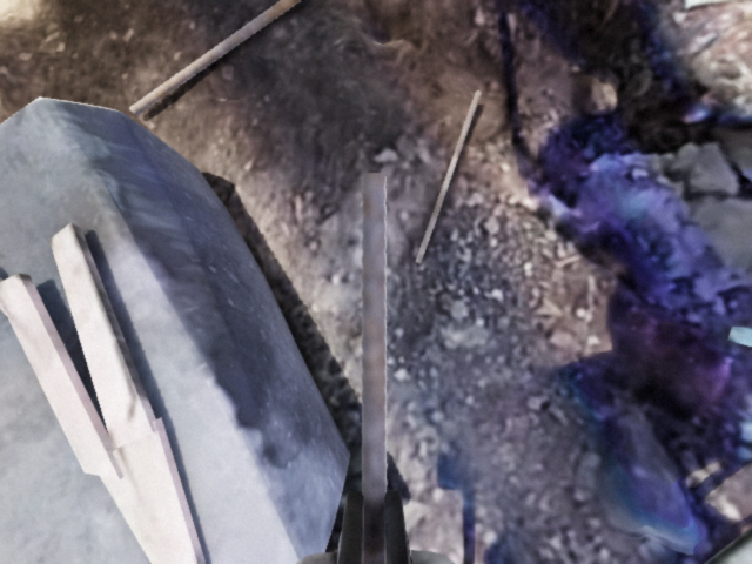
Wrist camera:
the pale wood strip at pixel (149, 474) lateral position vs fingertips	Left by 98 millimetres.
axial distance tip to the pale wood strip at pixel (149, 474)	27 millimetres.
